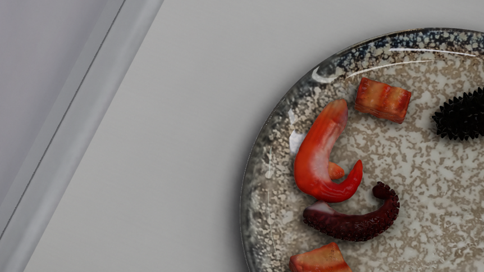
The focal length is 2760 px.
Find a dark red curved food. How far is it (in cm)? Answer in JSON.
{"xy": [387, 212], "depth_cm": 181.7}
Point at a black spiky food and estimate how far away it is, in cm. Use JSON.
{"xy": [478, 112], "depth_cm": 184.5}
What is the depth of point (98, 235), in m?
1.832
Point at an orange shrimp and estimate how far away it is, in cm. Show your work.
Position in the image: (314, 151)
Opposite edges: (315, 120), (336, 202)
Apparent span = √((336 − 315)² + (202 − 120)²) = 85 px
Actual span ≈ 6.0 cm
Depth = focal length × actual span ÷ apparent span = 2760 × 6.0 ÷ 85 = 194.8 cm
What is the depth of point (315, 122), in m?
1.848
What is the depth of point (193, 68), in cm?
189.2
